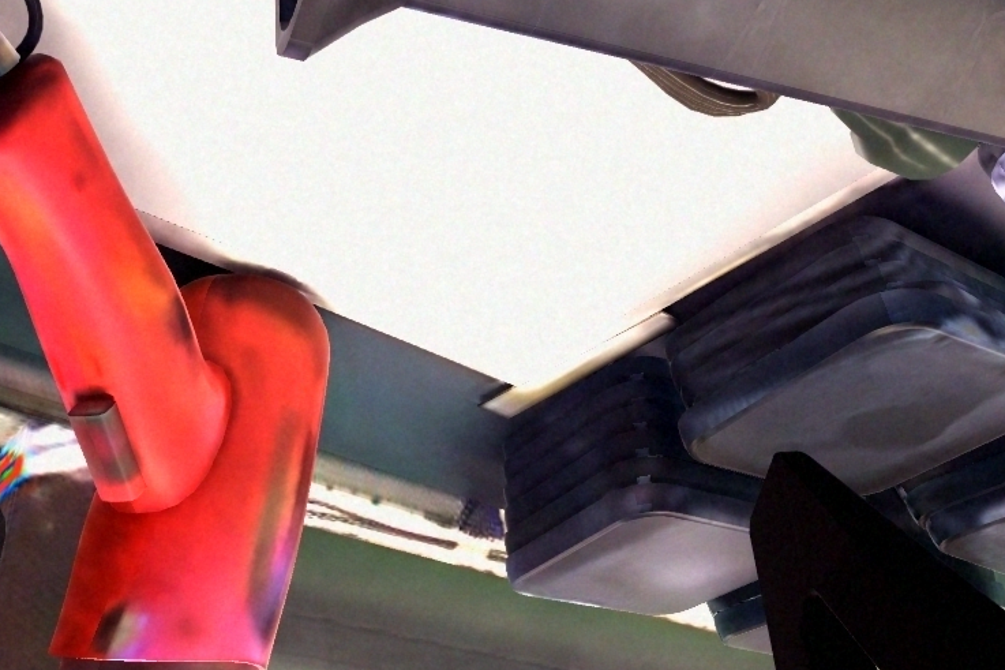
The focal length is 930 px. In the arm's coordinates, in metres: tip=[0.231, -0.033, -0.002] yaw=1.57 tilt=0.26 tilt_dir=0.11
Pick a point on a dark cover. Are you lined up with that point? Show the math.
Dark cover: at (859, 369)
Where the gripper would land: (367, 17)
Gap right in the picture ~ 0.173 m
Gap up in the picture ~ -0.187 m
Picture right, in the arm's axes = (cos(yaw), sin(yaw)) = (cos(1.57), sin(1.57)) = (0.001, 1.000)
Picture up, in the arm's axes = (-sin(yaw), cos(yaw)) = (-1.000, 0.001)
Move = gap right * picture right + gap up * picture up = 0.173 * (0.001, 1.000) + (-0.187) * (-1.000, 0.001) = (0.187, 0.173) m
Goal = tip + move = (0.231, -0.033) + (0.187, 0.173) = (0.418, 0.140) m
Distance to move = sqrt(0.187**2 + 0.173**2) = 0.255 m
Lined up (within 0.02 m)? 0.255 >= 0.02, so no
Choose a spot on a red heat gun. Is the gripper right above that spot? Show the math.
Red heat gun: at (233, 374)
Where the gripper would land: (367, 17)
Gap right in the picture ~ -0.054 m
Gap up in the picture ~ -0.198 m
Picture right, in the arm's axes = (cos(yaw), sin(yaw)) = (cos(1.57), sin(1.57)) = (0.001, 1.000)
Picture up, in the arm's axes = (-sin(yaw), cos(yaw)) = (-1.000, 0.001)
Move = gap right * picture right + gap up * picture up = -0.054 * (0.001, 1.000) + (-0.198) * (-1.000, 0.001) = (0.198, -0.054) m
Goal = tip + move = (0.231, -0.033) + (0.198, -0.054) = (0.429, -0.087) m
Distance to move = sqrt(0.198**2 + (-0.054)**2) = 0.205 m
Lined up (within 0.02 m)? 0.205 >= 0.02, so no
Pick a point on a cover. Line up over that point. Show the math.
Cover: at (712, 479)
Where the gripper would land: (367, 17)
Gap right in the picture ~ 0.151 m
Gap up in the picture ~ -0.293 m
Picture right, in the arm's axes = (cos(yaw), sin(yaw)) = (cos(1.57), sin(1.57)) = (0.001, 1.000)
Picture up, in the arm's axes = (-sin(yaw), cos(yaw)) = (-1.000, 0.001)
Move = gap right * picture right + gap up * picture up = 0.151 * (0.001, 1.000) + (-0.293) * (-1.000, 0.001) = (0.293, 0.151) m
Goal = tip + move = (0.231, -0.033) + (0.293, 0.151) = (0.524, 0.118) m
Distance to move = sqrt(0.293**2 + 0.151**2) = 0.330 m
Already lined up (within 0.02 m)? 0.330 >= 0.02, so no
